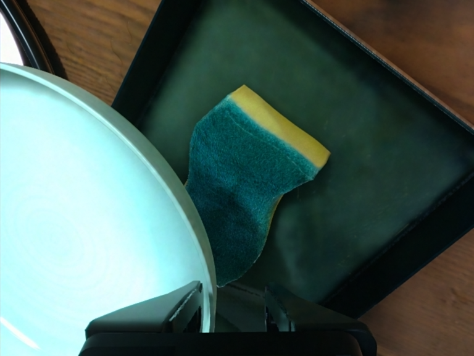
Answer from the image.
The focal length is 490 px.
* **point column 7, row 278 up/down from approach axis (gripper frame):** 0.9 in down
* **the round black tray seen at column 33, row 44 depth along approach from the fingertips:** 5.4 in
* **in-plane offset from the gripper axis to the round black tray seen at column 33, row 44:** 5.0 in left; 3.8 in up
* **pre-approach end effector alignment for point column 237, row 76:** 0.1 in right; 3.2 in up
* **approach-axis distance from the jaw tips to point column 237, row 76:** 4.1 in
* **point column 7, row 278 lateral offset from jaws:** 4.9 in left
